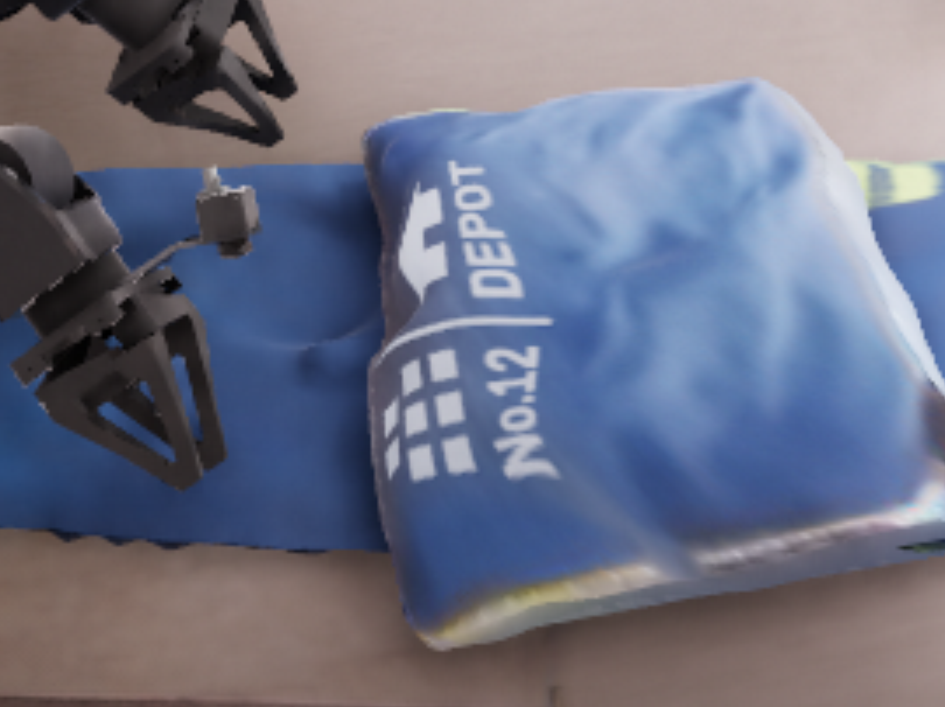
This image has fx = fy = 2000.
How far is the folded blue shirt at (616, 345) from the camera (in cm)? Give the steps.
Real size ≈ 29.4 cm
Opposite edges: (368, 393), (905, 290)
Apparent size = sqrt((905 - 368)^2 + (393 - 290)^2) = 547 px
Depth = focal length * real size / apparent size = 2000 * 29.4 / 547 = 107.5 cm
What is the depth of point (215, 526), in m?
1.051
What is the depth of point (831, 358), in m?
1.042
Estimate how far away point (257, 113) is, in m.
1.186
